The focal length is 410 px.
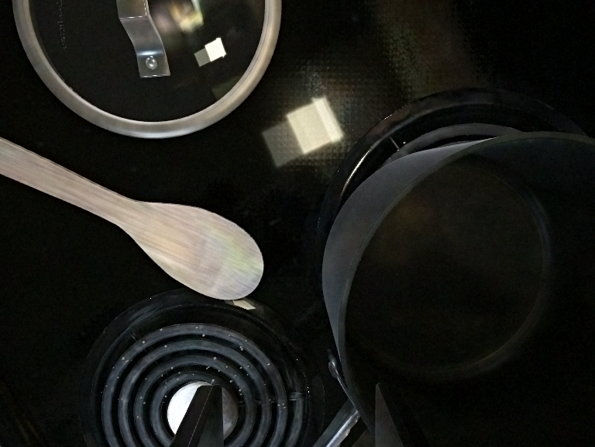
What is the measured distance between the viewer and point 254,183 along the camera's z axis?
300 mm

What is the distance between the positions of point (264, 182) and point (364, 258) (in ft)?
0.299

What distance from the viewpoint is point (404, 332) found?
0.300 meters

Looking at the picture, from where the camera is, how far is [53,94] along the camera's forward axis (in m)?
0.288

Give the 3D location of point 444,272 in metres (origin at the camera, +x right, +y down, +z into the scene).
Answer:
(0.106, 0.035, 0.295)

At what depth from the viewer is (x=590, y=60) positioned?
0.298 m

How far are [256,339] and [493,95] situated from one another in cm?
26.3

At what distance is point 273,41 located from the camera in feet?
0.912

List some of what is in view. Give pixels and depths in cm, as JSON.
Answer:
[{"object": "stove burner coil", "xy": [176, 399], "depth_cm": 30.4}, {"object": "wooden spoon", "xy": [194, 251], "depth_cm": 29.7}]

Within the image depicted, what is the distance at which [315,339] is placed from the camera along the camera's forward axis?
31.5cm

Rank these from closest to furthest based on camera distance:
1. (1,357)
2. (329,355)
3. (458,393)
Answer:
(329,355)
(458,393)
(1,357)

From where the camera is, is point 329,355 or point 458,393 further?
point 458,393

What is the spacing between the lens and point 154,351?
0.297 m

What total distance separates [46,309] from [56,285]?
0.019 m

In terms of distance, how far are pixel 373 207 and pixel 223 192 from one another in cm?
13.6

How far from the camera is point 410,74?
29.4cm

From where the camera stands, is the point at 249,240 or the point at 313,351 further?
the point at 313,351

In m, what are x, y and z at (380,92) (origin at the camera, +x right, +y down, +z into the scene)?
(0.060, -0.094, 0.295)
